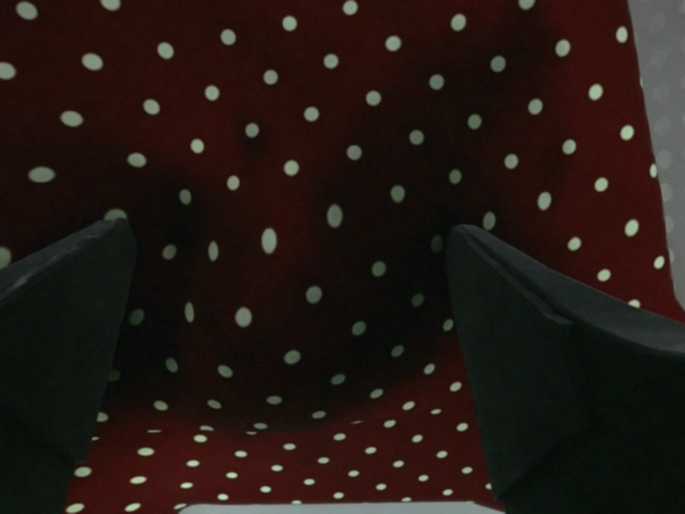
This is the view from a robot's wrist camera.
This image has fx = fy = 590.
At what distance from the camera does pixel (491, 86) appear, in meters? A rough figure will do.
0.15 meters from the camera.

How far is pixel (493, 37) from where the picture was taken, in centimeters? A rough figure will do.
Roughly 14 centimeters.

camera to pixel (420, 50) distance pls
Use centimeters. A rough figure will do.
15 centimeters from the camera.

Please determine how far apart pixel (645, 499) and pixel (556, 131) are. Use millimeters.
roughly 104 millimeters

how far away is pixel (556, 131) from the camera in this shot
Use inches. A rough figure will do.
That's 6 inches.

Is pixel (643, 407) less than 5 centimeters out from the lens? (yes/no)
no

